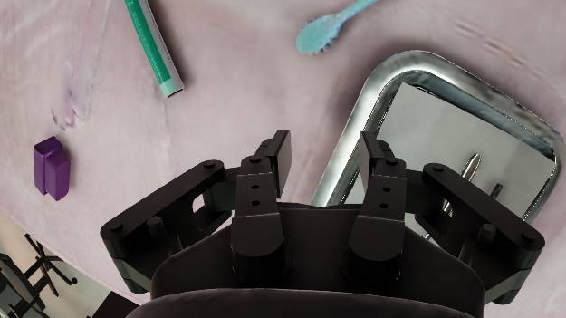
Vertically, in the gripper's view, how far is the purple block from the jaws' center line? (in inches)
down 1.2
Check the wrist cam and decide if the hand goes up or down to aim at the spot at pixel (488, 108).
up
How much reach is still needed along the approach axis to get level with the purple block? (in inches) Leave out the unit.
1.0
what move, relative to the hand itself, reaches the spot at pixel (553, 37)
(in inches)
right 6.9, up 3.1, forward 1.5
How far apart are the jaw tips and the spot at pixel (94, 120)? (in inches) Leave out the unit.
8.6
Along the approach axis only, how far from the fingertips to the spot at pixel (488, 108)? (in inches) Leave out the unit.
0.9
